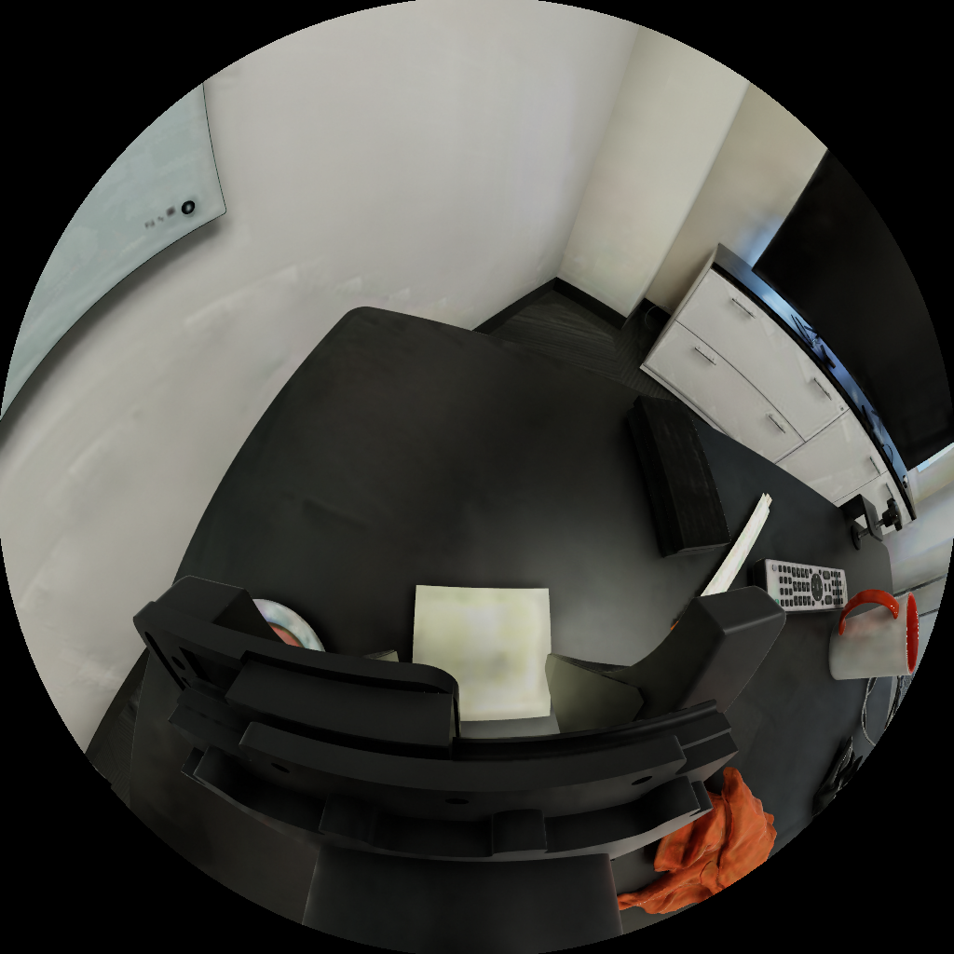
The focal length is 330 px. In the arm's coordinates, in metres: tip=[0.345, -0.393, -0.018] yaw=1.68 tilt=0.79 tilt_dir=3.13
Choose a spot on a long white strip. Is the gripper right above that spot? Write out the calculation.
Long white strip: pixel (715, 587)
Going straight down, the gripper lands at: (467, 657)
Offset right in the image ≈ 0.191 m
Offset up in the image ≈ 0.031 m
Image right, in the arm's axes = (cos(yaw), sin(yaw)) = (cos(1.68), sin(1.68)) = (-0.109, 0.994)
Image up, in the arm's axes = (-sin(yaw), cos(yaw)) = (-0.994, -0.109)
Move = offset right × image right + offset up × image up = 0.191 × (-0.109, 0.994) + 0.031 × (-0.994, -0.109) = (-0.052, 0.186) m
New position = tip + move = (0.345, -0.393) + (-0.052, 0.186) = (0.293, -0.207) m
Length of the move = √((-0.052)² + 0.186²) = 0.193 m
Lined up (within 0.02 m)? 0.193 ≥ 0.02, so no
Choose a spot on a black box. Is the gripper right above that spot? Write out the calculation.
Black box: pixel (685, 534)
Going straight down, the gripper lands at: (467, 657)
Offset right in the image ≈ 0.143 m
Offset up in the image ≈ 0.069 m
Image right, in the arm's axes = (cos(yaw), sin(yaw)) = (cos(1.68), sin(1.68)) = (-0.109, 0.994)
Image up, in the arm's axes = (-sin(yaw), cos(yaw)) = (-0.994, -0.109)
Move = offset right × image right + offset up × image up = 0.143 × (-0.109, 0.994) + 0.069 × (-0.994, -0.109) = (-0.084, 0.135) m
New position = tip + move = (0.345, -0.393) + (-0.084, 0.135) = (0.261, -0.258) m
Length of the move = √((-0.084)² + 0.135²) = 0.159 m
Lined up (within 0.02 m)? 0.159 ≥ 0.02, so no
